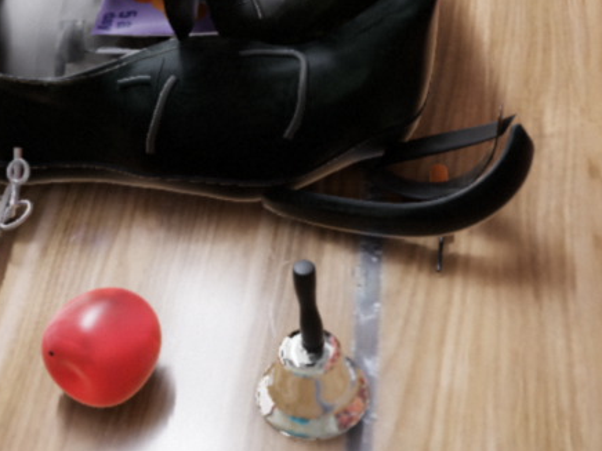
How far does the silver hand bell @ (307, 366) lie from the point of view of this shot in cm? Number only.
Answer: 71.5
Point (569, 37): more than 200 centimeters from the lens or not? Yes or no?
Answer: no
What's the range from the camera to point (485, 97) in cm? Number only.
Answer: 97.5
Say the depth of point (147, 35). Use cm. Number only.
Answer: 93.1
